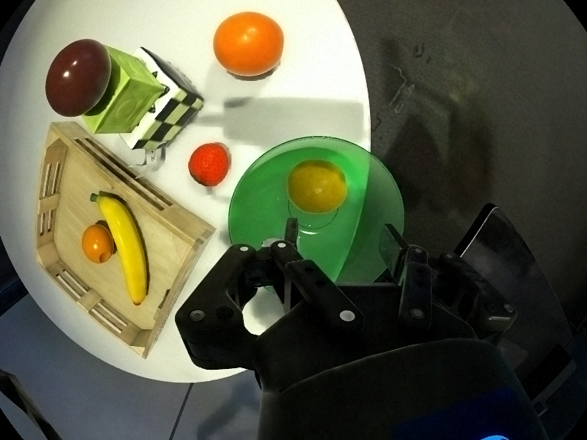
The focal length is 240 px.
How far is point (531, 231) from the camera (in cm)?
104.9
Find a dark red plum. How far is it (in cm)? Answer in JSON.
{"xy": [84, 79], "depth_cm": 8.7}
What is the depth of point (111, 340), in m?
0.384
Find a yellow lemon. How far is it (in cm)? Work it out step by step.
Location: (322, 192)
Edges: (286, 186), (346, 186)
Size in the image = 346 − 286 = 60 px
Actual size ≈ 5.8 cm
Depth = focal length × actual size / size in the image = 240 × 5.8 / 60 = 23.2 cm
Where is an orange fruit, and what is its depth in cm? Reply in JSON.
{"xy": [93, 244], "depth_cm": 25.0}
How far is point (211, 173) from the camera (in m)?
0.231
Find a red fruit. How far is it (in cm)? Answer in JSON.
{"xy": [212, 163], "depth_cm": 22.8}
